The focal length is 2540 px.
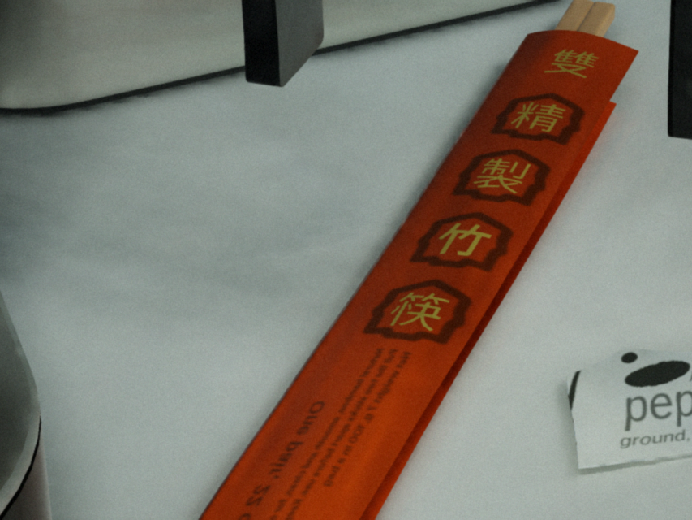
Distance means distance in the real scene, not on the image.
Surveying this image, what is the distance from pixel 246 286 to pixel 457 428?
0.067 m

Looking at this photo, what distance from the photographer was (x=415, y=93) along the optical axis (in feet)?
1.932

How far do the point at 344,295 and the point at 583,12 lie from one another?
127 millimetres

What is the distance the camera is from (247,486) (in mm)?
448

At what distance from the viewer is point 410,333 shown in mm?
484

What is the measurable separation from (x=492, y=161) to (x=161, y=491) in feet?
0.392

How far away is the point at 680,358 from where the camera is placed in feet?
1.600

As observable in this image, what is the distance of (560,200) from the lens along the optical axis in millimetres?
541

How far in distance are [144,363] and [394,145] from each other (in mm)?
99

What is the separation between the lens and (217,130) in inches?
22.70

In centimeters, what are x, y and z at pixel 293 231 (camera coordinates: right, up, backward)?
(-1.1, 0.6, -53.7)

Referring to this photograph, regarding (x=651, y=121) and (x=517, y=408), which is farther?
(x=651, y=121)

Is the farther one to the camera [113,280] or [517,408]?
[113,280]

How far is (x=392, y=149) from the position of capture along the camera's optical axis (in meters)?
0.566

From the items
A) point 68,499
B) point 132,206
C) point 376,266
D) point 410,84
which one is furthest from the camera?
point 410,84

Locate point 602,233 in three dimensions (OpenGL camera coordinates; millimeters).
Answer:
(54, 6, -532)

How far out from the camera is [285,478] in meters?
0.448
